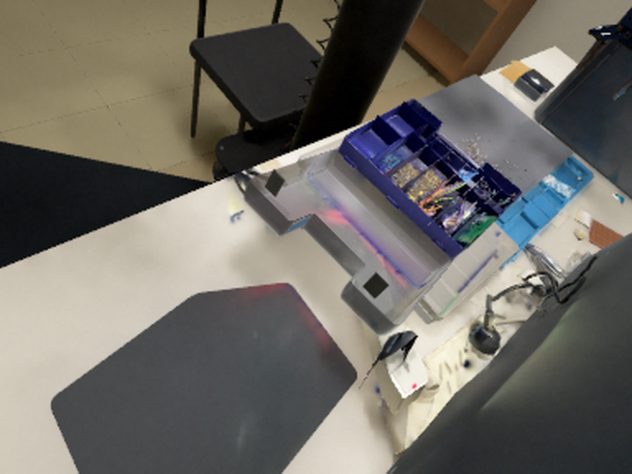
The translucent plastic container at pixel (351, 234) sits 23 inches from the camera.
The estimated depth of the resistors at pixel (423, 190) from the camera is 25 inches.
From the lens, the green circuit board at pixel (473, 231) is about 24 inches away.
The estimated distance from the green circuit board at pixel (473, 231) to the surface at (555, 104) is 23 inches.
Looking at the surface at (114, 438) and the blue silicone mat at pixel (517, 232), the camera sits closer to the surface at (114, 438).
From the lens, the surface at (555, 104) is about 39 inches away.
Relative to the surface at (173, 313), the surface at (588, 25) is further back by 64 inches.
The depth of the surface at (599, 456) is 11 inches.
